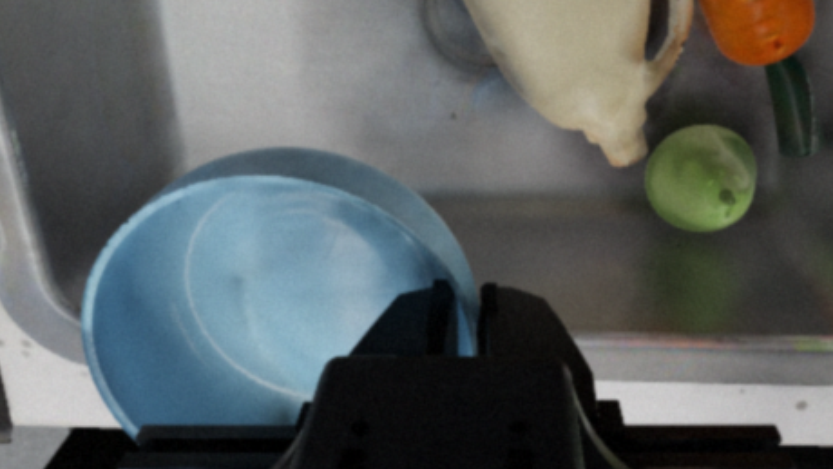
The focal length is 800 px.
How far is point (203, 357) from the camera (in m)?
0.181
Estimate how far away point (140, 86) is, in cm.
25.3
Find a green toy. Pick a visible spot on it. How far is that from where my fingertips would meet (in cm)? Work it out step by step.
Where the fingertips would meet: pixel (469, 328), depth: about 16.4 cm
Green toy: pixel (719, 160), depth: about 23.5 cm
Forward = object depth - fingertip depth = 23.5 - 16.4 = 7.1 cm
Right of the fingertips: about 7.1 cm
Down from the fingertips: about -4.1 cm
Total distance = sqrt(forward^2 + right^2 + down^2) = sqrt(7.1^2 + 7.1^2 + (-4.1)^2) = 10.8 cm
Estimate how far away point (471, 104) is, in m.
0.265
